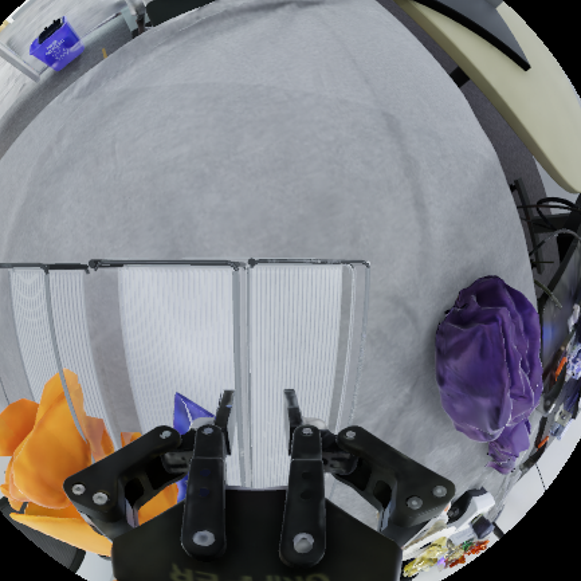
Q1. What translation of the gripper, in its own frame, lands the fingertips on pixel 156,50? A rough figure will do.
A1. 10 centimetres left, 30 centimetres up, 4 centimetres forward

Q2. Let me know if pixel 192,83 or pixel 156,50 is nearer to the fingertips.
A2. pixel 192,83

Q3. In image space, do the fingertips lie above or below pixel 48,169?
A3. below

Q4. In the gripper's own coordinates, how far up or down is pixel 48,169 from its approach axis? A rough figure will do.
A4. 18 centimetres up

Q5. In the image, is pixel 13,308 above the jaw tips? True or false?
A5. true

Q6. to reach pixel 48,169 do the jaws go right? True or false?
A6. false

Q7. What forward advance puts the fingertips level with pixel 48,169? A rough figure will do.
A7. 4 centimetres

